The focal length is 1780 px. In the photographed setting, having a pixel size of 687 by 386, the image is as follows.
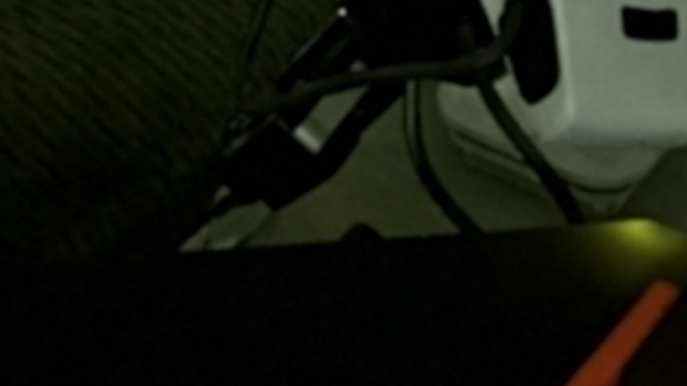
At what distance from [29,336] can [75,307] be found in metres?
0.01

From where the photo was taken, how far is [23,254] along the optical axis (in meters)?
0.85

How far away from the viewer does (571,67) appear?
0.49m

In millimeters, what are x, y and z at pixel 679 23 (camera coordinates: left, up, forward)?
(-98, 49, 517)

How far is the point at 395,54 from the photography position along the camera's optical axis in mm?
570

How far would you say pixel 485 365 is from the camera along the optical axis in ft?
1.14

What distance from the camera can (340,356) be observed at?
0.35 meters

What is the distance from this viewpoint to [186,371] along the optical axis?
0.35 metres

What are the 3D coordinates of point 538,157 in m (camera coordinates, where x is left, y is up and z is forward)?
(-0.054, 0.010, 0.490)

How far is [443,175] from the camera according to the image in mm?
824

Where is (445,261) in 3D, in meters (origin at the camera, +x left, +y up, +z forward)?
(-0.021, -0.014, 0.367)

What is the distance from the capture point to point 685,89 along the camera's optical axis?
51.6cm

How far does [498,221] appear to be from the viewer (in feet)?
2.63
